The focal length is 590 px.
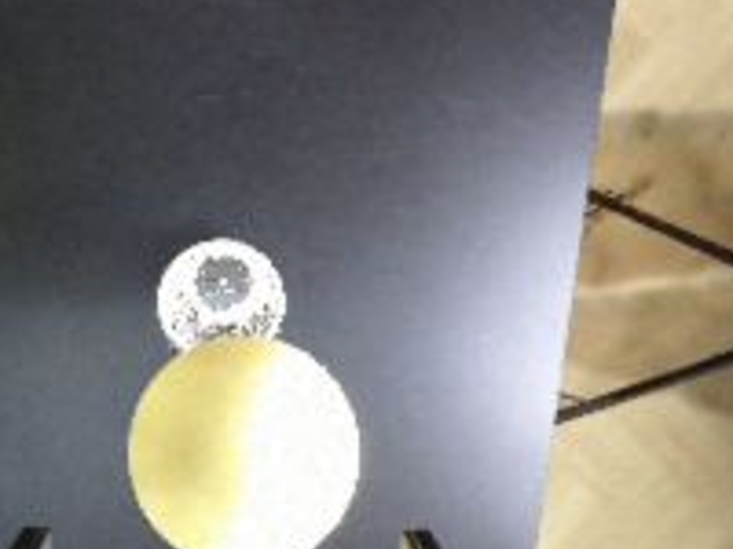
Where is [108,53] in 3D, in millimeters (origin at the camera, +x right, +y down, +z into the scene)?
(-135, -113, 290)

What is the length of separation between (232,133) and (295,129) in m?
0.033

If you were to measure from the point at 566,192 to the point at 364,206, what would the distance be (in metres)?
0.107

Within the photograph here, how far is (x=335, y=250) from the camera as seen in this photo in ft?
1.087

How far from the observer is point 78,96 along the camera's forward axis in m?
0.289

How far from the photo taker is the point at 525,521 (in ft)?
1.253

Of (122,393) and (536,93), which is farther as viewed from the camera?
(536,93)

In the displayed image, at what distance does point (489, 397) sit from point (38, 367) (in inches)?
10.32

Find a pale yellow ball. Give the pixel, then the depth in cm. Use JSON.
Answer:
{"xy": [221, 470], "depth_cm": 14.8}

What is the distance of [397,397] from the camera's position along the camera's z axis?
352mm

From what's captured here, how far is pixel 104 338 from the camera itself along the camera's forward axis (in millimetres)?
308

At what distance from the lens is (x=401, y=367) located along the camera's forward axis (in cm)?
35.0

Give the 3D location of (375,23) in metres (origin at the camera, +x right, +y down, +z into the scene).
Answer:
(-0.002, -0.125, 0.320)

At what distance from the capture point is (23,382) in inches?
11.80

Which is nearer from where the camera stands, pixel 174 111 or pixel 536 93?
pixel 174 111

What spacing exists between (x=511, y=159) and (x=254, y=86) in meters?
0.141

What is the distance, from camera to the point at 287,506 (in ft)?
0.504
